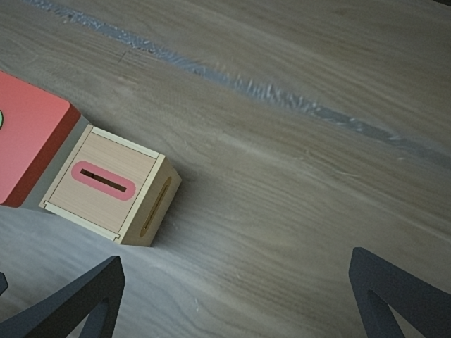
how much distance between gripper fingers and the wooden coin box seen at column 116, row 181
17.6 centimetres
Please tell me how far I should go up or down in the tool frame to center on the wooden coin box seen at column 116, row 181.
3.7 centimetres down
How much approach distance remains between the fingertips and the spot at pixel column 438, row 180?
21.4 centimetres
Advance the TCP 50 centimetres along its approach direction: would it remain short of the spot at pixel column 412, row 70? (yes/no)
No
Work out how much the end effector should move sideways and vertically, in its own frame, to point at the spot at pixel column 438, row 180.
24.2 centimetres right / 7.4 centimetres down
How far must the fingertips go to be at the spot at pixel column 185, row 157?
25.1 centimetres
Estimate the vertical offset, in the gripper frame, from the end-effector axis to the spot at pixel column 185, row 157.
5.6 centimetres down
